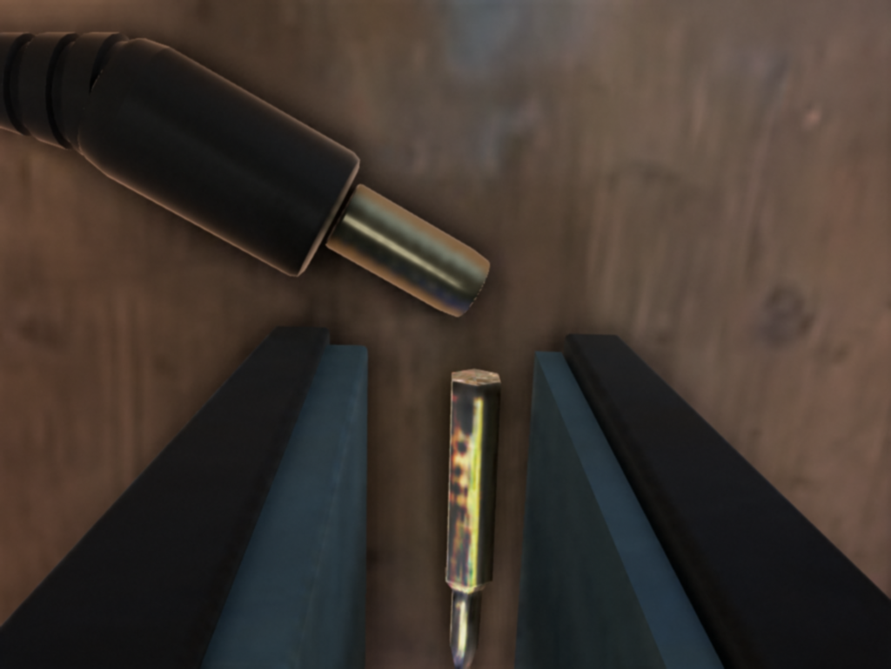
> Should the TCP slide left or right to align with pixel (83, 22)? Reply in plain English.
To line up with pixel (83, 22), the gripper must shift left.
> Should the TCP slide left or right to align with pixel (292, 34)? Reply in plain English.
To line up with pixel (292, 34), the gripper must shift left.
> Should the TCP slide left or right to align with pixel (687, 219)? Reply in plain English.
To line up with pixel (687, 219), the gripper must shift right.
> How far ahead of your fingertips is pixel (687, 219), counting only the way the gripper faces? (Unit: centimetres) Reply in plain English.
Along the gripper's pointing direction, pixel (687, 219) lies ahead of the fingertips by 0.5 centimetres.
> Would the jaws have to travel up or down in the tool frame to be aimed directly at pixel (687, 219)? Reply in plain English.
In the tool frame, the vertical direction toward pixel (687, 219) is up.
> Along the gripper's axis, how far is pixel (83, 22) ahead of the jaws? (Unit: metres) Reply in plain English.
In the pointing direction, the distance still to close between the jaws and pixel (83, 22) is 0.005 metres.
